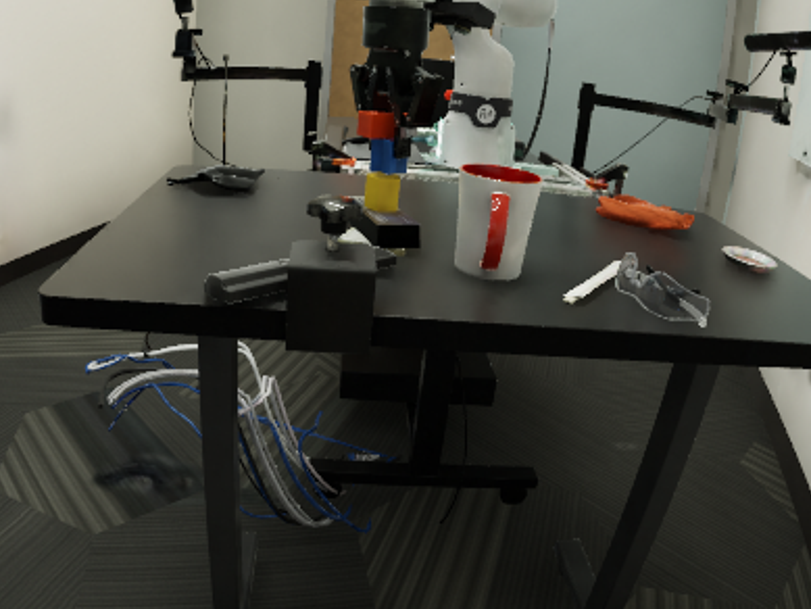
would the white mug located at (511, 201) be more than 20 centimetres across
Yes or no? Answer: No
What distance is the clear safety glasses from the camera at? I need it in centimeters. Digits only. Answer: 63.8
